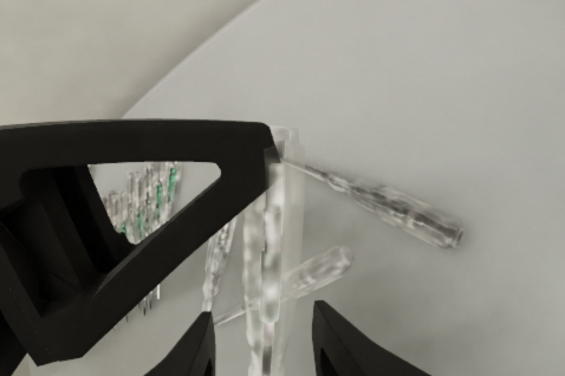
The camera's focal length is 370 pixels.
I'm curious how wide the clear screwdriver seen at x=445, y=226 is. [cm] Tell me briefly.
Approximately 1.8 centimetres.
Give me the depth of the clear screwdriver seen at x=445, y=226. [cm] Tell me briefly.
16.2 centimetres from the camera.
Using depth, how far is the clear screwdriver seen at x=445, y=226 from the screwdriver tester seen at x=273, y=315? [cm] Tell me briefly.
Straight line: 11.1 centimetres.
